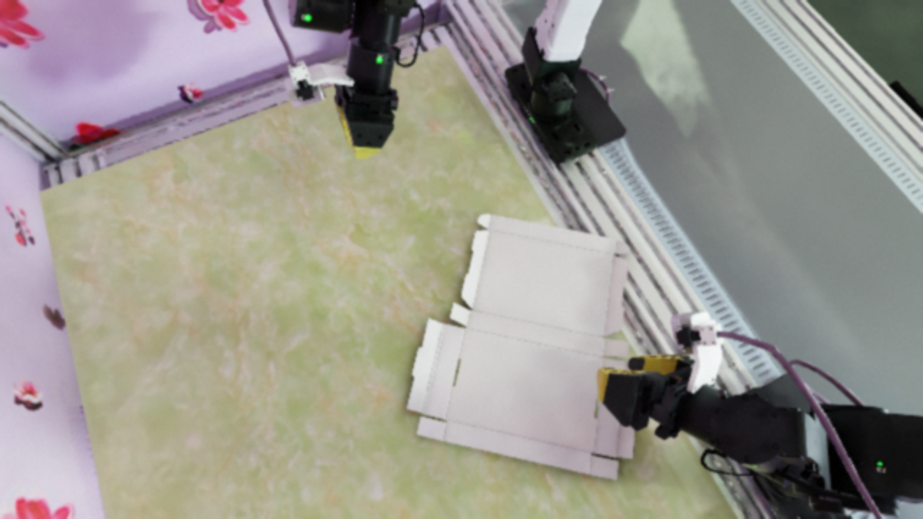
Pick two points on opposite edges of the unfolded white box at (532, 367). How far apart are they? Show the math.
Physical size ≈ 33.8 cm
Edge pixels: (513, 456), (562, 228)
Size in the image = √((562 - 513)² + (456 - 228)²) = 233 px
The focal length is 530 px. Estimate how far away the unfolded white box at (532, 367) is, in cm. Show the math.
Depth = focal length × physical size / size in the image = 530 × 33.8 / 233 = 76.9 cm
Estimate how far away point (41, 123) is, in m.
0.840
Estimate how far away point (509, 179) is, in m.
0.840
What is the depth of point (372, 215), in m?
0.813
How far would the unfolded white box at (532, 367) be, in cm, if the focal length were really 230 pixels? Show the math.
Depth = focal length × physical size / size in the image = 230 × 33.8 / 233 = 33.4 cm
